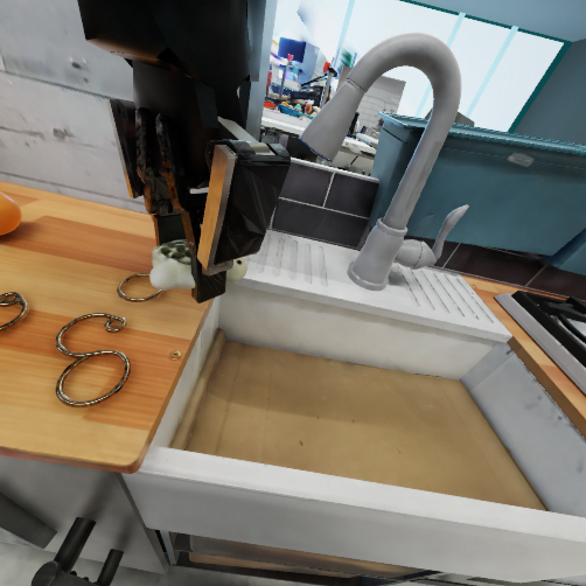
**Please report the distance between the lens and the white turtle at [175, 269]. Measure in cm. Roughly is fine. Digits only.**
15

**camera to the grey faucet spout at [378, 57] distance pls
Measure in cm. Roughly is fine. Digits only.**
17

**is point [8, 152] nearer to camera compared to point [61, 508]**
No

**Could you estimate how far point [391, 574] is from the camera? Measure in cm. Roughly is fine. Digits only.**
39

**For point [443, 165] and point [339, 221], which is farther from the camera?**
point [339, 221]

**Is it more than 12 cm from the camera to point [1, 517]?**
Yes

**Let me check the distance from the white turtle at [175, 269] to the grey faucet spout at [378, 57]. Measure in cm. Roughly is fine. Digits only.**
21

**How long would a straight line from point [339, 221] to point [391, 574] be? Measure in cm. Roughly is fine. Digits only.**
48

